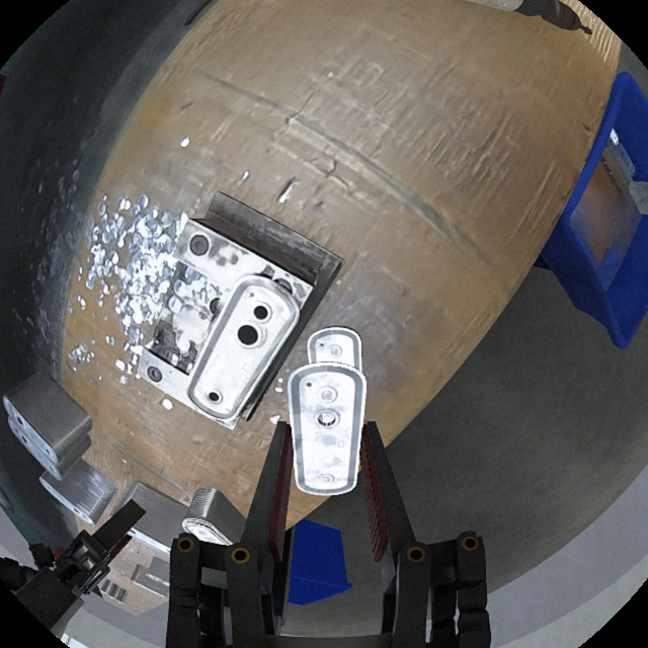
1. Along the approach axis, how far is the metal block ahead of the jaws? In centimetres, please.
about 2.5 cm
2. What translation, sideways and vertical only, points the jaws at the metal block? In centimetres, please.
left 5.6 cm and up 5.6 cm
